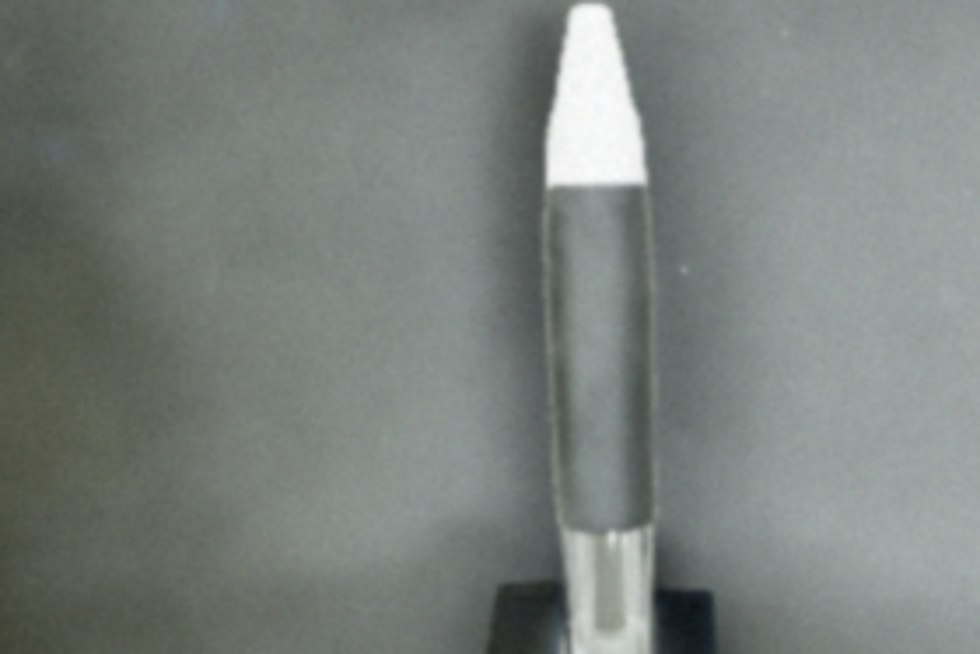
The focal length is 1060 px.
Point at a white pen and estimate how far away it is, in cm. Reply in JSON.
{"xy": [596, 519], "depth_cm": 10.4}
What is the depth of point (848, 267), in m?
0.127
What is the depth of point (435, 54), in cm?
12.7
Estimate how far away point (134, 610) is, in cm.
13.1
